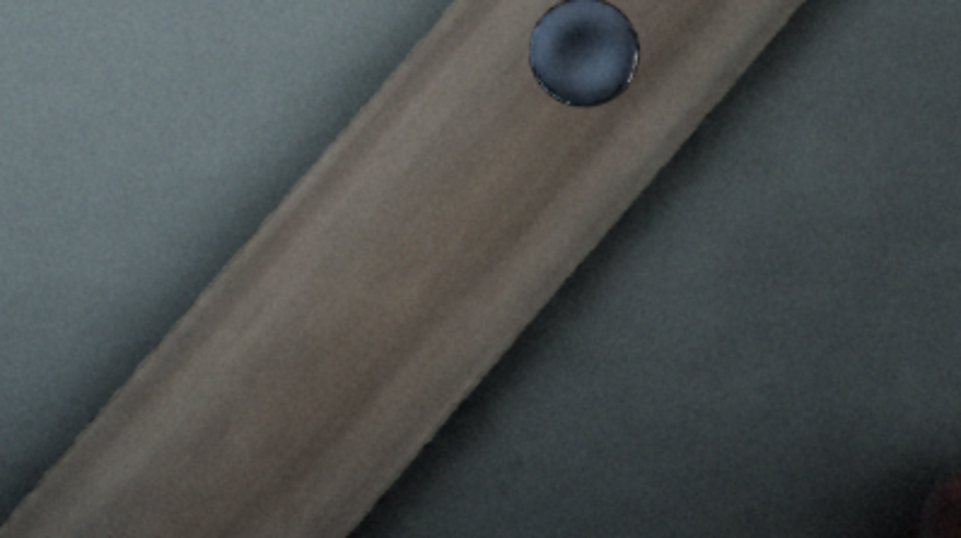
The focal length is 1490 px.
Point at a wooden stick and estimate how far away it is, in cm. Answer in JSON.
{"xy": [455, 165], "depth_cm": 10.0}
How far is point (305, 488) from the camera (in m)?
0.10
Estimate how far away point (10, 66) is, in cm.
10.8
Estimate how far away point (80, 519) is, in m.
0.10
